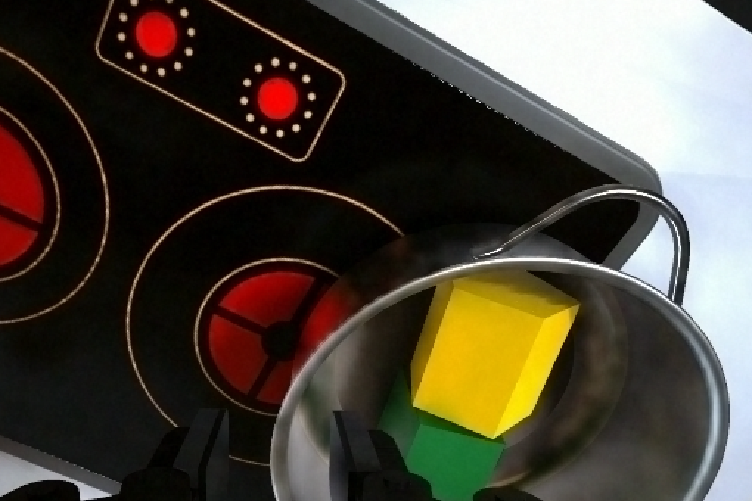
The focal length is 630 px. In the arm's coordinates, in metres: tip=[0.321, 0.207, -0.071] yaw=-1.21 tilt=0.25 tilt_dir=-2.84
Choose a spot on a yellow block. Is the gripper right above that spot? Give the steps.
Yellow block: at (497, 349)
Where the gripper would land: (280, 420)
Offset right in the image ~ 0.058 m
Offset up in the image ~ 0.015 m
Image right, in the arm's axes = (cos(yaw), sin(yaw)) = (cos(-1.21), sin(-1.21)) = (0.353, -0.936)
Image up, in the arm's axes = (-sin(yaw), cos(yaw)) = (0.936, 0.353)
Move = offset right * image right + offset up * image up = 0.058 * (0.353, -0.936) + 0.015 * (0.936, 0.353) = (0.035, -0.049) m
Target = tip + move = (0.321, 0.207) + (0.035, -0.049) = (0.356, 0.158) m
Distance to move = sqrt(0.035**2 + (-0.049)**2) = 0.060 m
Lined up (within 0.02 m)? 0.060 >= 0.02, so no
